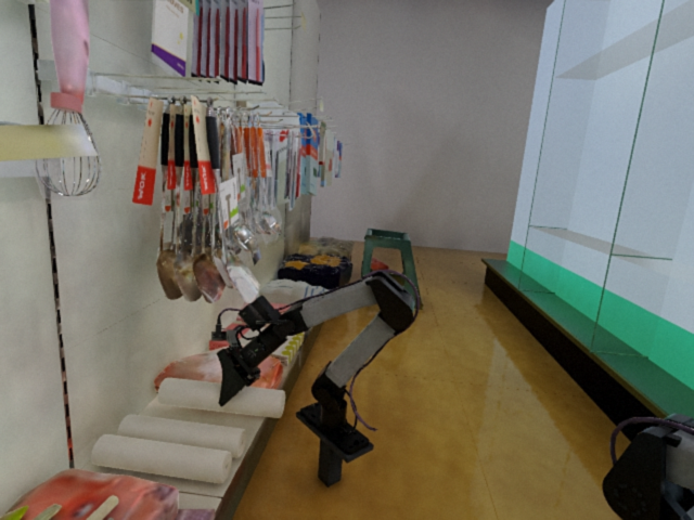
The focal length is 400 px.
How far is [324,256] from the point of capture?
2.469m

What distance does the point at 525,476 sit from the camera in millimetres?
1080

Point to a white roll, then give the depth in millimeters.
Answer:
[179,389], 926 millimeters

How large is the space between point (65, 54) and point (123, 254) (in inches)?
23.03

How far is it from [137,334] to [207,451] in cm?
36.7

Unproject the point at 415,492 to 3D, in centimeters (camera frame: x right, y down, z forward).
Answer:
(17.2, 57.9, 99.8)

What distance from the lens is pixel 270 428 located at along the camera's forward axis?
115.8 centimetres

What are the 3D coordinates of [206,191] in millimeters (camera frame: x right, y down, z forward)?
(-255, -125, 726)

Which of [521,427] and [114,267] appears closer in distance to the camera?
[114,267]

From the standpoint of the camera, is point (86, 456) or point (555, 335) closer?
point (86, 456)

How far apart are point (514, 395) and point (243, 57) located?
144.2cm

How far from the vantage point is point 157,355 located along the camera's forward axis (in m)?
1.134

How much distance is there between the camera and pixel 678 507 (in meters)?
0.466

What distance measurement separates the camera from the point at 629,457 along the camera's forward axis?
0.488 metres

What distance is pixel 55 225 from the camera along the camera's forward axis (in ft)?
2.422

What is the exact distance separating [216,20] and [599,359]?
1.598 meters

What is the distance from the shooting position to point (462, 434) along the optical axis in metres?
1.237

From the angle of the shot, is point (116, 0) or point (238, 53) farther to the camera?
point (238, 53)
